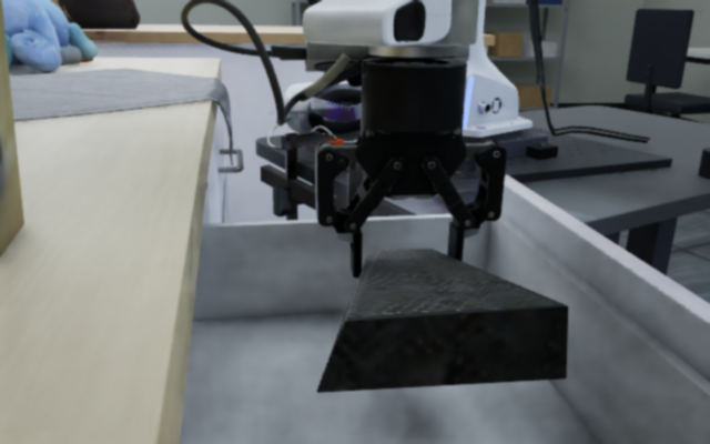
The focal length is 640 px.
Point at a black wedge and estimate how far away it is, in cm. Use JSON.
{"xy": [459, 310], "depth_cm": 35.8}
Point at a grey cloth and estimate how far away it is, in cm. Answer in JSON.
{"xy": [142, 84], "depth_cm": 85.4}
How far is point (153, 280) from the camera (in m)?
0.27
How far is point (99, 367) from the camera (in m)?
0.21
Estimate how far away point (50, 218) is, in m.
0.34
